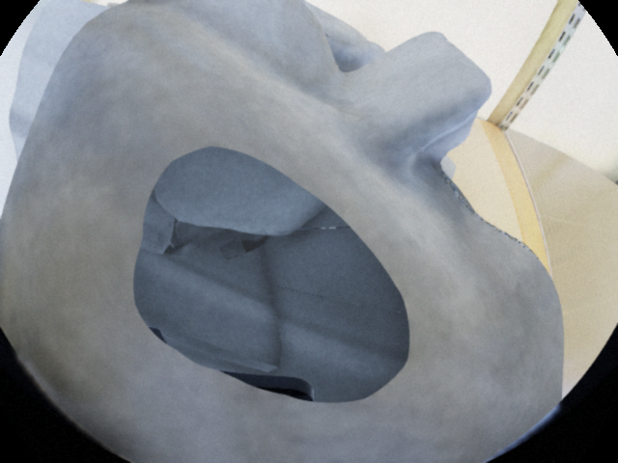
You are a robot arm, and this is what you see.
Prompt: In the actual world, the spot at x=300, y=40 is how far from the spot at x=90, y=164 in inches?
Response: 2.0 in.

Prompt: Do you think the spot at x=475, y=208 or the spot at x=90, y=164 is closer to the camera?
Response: The spot at x=90, y=164.

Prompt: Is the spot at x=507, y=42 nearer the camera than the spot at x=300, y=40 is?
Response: Nope.

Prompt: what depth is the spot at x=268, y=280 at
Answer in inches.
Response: 3.6 in.

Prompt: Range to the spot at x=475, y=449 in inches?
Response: 0.5 in.

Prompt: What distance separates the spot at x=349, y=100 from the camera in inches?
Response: 1.8 in.

